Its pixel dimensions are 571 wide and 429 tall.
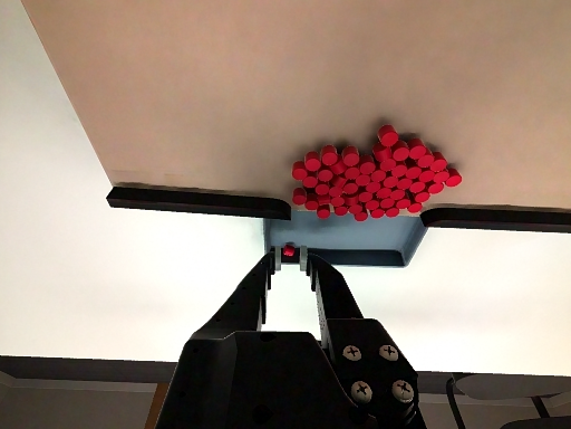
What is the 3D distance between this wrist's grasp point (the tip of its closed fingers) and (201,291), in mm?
104

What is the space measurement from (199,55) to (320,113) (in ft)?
0.137

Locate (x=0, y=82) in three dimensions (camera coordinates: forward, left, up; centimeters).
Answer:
(11.0, 11.0, 5.1)

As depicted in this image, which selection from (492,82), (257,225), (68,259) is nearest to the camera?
(492,82)

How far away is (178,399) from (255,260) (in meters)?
0.117

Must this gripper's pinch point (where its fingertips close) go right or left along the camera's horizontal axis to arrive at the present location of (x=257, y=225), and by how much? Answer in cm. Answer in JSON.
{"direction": "left", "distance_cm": 2.8}

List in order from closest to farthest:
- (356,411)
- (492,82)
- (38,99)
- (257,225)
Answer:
1. (356,411)
2. (492,82)
3. (38,99)
4. (257,225)

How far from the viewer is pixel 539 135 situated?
101 millimetres

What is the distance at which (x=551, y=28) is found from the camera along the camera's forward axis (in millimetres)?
79

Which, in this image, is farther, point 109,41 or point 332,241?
point 332,241

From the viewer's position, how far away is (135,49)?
0.086m

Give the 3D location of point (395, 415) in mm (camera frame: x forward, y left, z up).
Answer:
(64, -25, -45)

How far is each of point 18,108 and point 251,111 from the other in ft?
0.330

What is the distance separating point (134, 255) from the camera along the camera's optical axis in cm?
18.7

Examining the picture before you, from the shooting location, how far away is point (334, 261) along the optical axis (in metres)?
0.169

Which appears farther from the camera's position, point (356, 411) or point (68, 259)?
point (68, 259)

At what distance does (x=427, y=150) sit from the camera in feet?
0.337

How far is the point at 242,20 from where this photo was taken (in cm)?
8.0

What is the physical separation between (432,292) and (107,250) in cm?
22.6

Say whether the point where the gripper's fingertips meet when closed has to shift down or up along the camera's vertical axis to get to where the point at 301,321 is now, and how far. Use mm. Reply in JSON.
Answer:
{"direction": "down", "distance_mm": 70}

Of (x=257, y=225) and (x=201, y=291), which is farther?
(x=201, y=291)

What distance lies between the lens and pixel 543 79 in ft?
0.289

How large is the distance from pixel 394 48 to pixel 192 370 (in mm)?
108

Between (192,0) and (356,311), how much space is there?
4.39 inches

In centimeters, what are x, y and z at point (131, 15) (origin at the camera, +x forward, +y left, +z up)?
(7.9, 4.3, 5.5)

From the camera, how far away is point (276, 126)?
10.2 centimetres

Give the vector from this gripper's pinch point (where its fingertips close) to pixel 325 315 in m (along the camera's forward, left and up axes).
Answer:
(-0.048, -0.003, -0.016)
